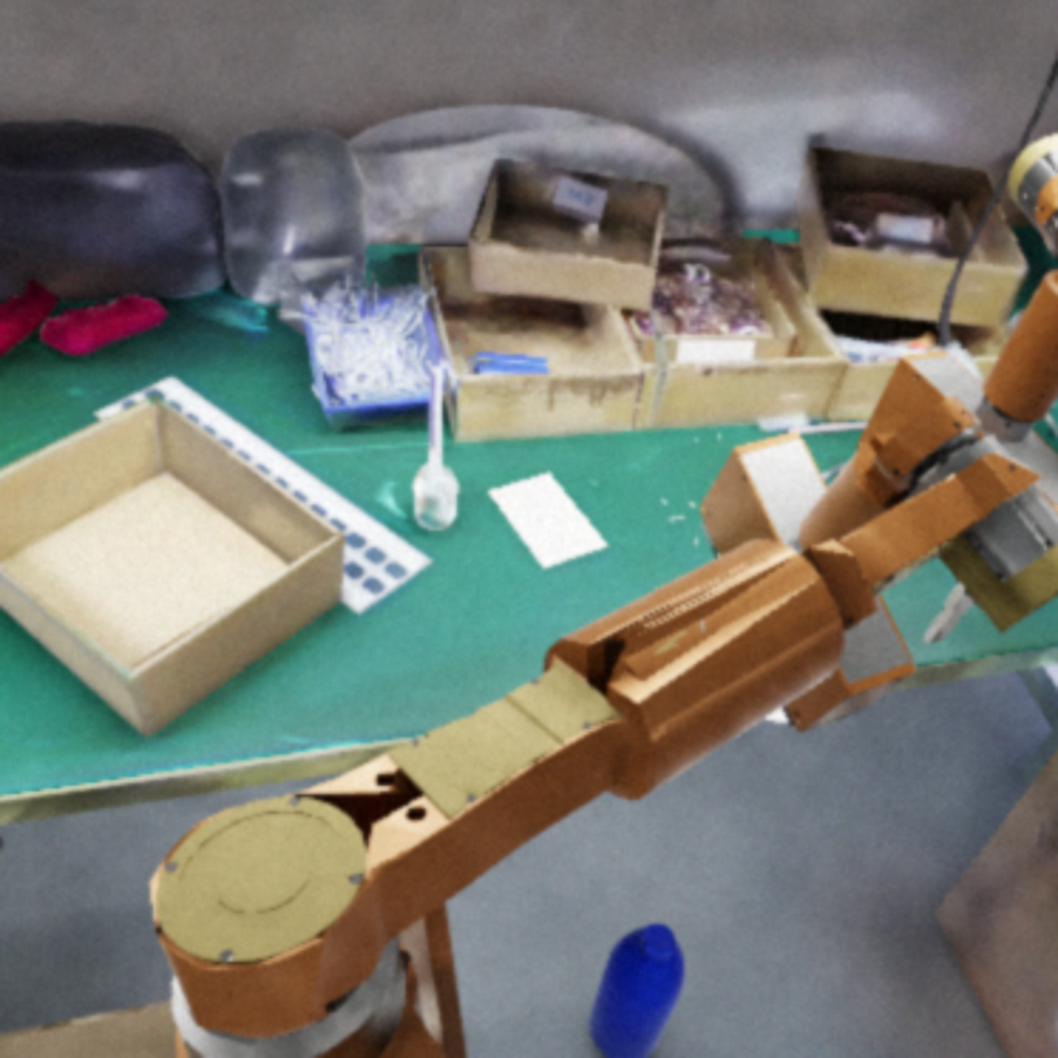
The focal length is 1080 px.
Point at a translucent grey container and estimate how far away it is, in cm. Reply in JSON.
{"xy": [285, 180], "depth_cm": 97.4}
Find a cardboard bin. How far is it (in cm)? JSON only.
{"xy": [730, 404], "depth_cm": 102.0}
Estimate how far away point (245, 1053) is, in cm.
29.0
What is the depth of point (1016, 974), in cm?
137.2
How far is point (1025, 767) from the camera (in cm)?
171.6
